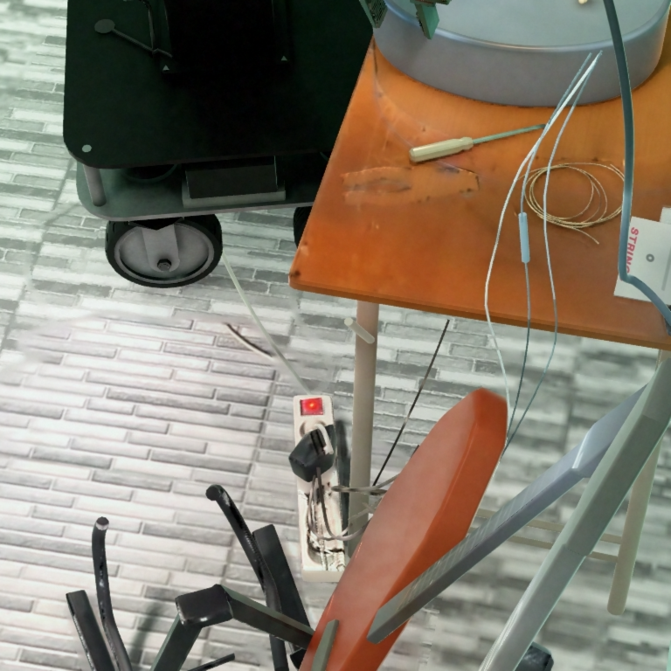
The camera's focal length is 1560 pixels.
(1) Need the closer of the black guitar stand seen at (183,634) and the point at (159,113) to the camera. Reply in plain English.
Solution: The black guitar stand seen at (183,634) is closest.
(2) How far is the black guitar stand seen at (183,634) from the screwdriver seen at (433,153)? [feet] Reply in plain English.
Solution: My estimate is 1.9 ft.
(3) Based on this photo, what's the distance between the point at (294,2) and the point at (130,207)? [feet] Reply in plain English.
Solution: It comes to 1.2 ft.
(4) I need to know: is the point at (130,207) nearer the camera than the screwdriver seen at (433,153) is? Answer yes or no.
Solution: no
(5) Quick one: depth of the point at (387,644)? [feet] Reply in plain English.
Solution: Estimated at 5.5 ft.
(6) What's the distance from my viewpoint to the point at (244,173)? [feet] Reply in plain English.
Solution: It's about 6.8 ft away.
(7) which is nearer, the point at (370,559) or the point at (294,2)
Reply in plain English.
Solution: The point at (370,559) sits closer.
